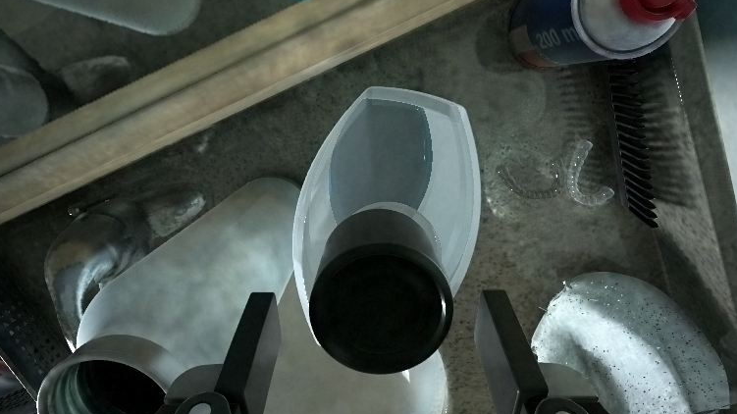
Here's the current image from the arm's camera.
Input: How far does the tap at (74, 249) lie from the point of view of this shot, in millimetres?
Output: About 303 mm.
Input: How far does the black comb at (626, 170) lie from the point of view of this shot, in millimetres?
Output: About 342 mm.
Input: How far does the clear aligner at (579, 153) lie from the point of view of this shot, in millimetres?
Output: About 361 mm.
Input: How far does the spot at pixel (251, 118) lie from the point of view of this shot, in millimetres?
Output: About 365 mm.
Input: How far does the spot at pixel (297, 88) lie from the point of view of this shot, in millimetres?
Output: About 358 mm.
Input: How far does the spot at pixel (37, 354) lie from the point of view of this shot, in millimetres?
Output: About 392 mm.
